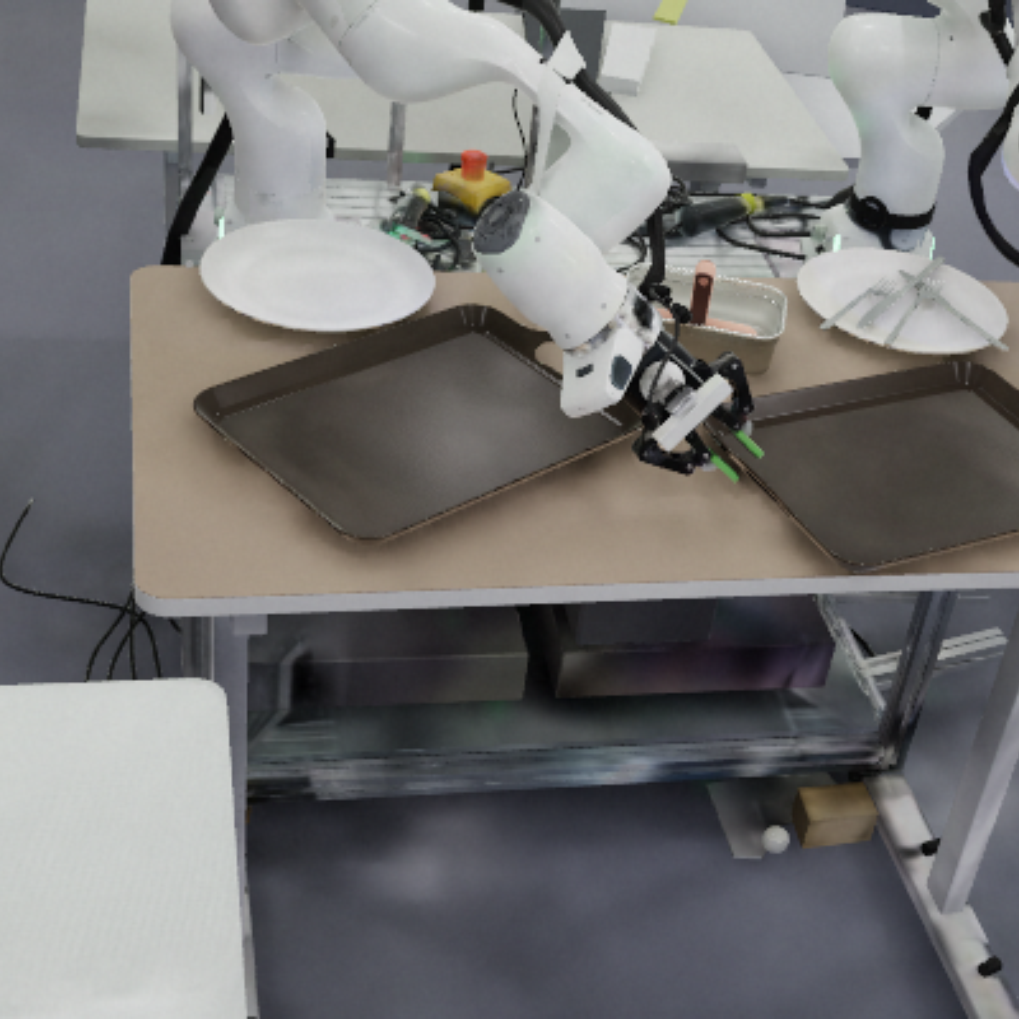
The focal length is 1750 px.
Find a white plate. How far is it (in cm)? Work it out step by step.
Pixel: (266, 271)
Opposite edges: (201, 275), (433, 275)
Size in pixels = 433 - 201 = 232 px
Actual size: about 25.6 cm
Distance from the camera = focal length * actual size / size in pixels = 1750 * 25.6 / 232 = 193.1 cm
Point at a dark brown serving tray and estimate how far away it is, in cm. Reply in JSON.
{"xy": [946, 434], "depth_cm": 191.5}
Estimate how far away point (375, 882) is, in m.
2.451
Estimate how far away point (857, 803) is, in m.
2.641
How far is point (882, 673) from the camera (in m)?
2.803
